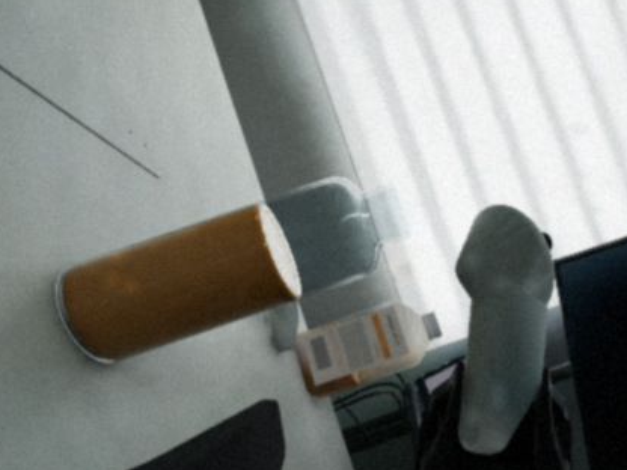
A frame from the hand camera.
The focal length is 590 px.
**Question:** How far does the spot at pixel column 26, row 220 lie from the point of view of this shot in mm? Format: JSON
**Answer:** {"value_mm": 401}

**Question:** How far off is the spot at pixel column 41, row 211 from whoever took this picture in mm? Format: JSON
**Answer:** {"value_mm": 420}

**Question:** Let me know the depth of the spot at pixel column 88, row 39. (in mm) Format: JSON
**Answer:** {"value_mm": 621}

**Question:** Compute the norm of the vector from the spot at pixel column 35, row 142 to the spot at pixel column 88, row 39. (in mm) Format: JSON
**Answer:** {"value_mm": 202}

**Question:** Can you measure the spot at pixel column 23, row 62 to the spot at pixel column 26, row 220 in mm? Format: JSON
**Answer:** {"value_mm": 137}

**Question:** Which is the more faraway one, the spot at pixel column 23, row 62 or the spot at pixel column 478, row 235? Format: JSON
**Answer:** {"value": "spot at pixel column 23, row 62"}

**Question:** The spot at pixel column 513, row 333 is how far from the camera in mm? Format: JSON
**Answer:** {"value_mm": 275}

